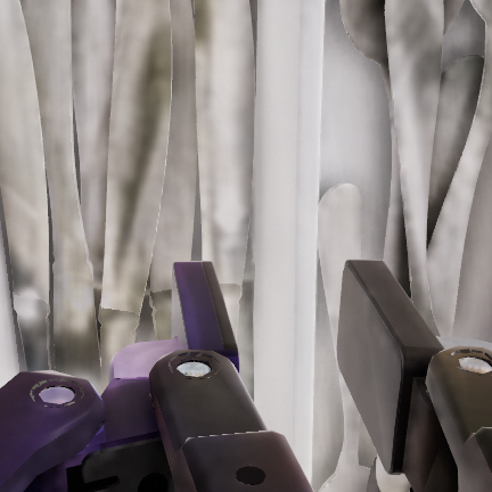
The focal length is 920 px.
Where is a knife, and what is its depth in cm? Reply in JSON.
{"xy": [146, 62], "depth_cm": 24.8}
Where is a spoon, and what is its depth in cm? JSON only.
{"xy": [417, 92], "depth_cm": 25.7}
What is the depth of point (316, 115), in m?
0.228
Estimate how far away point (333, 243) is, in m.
0.280
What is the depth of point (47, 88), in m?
0.257
